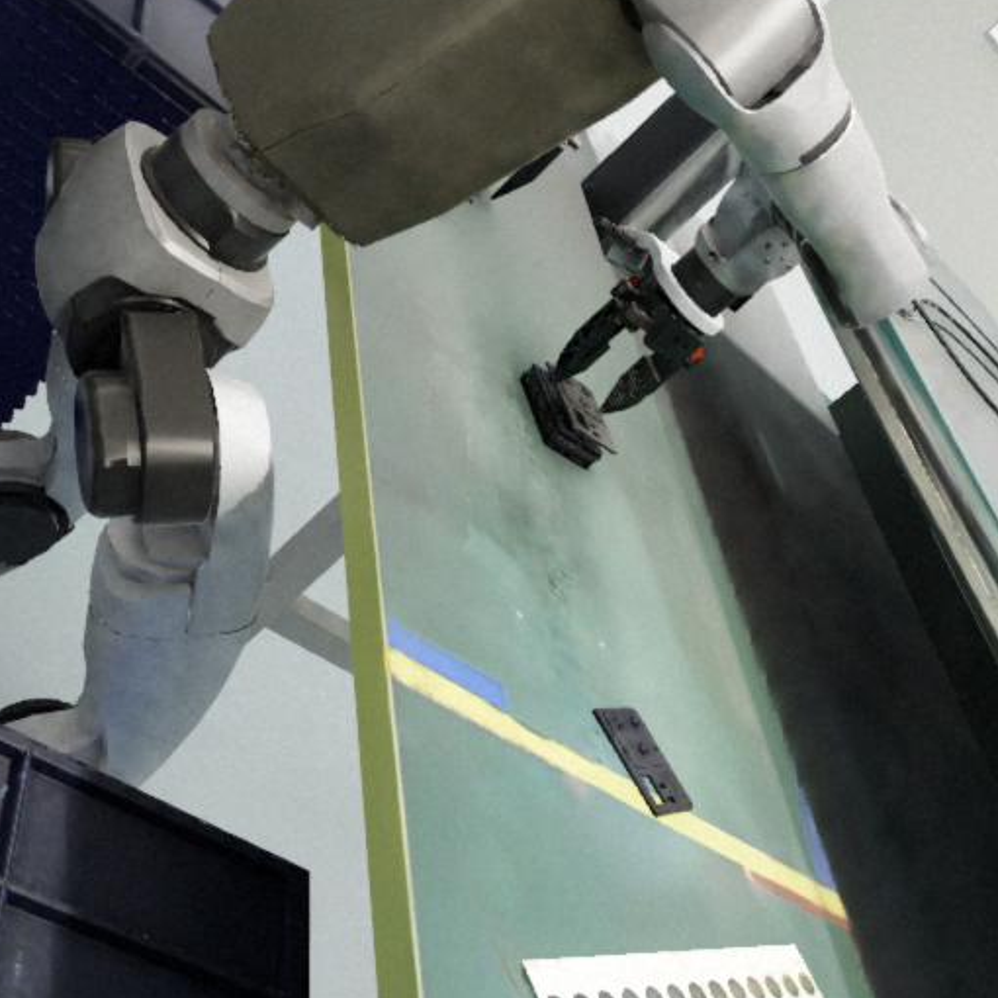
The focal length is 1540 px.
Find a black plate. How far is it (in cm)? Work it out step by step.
Location: (621, 742)
Edges: (612, 708), (675, 813)
Span in pixels = sqrt((675 - 612)^2 + (813 - 708)^2) = 122 px
Actual span: about 7.4 cm
Distance = focal length * actual span / span in pixels = 1540 * 7.4 / 122 = 93.4 cm
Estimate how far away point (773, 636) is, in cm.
124.7
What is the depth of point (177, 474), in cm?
90.5
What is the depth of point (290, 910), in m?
0.91
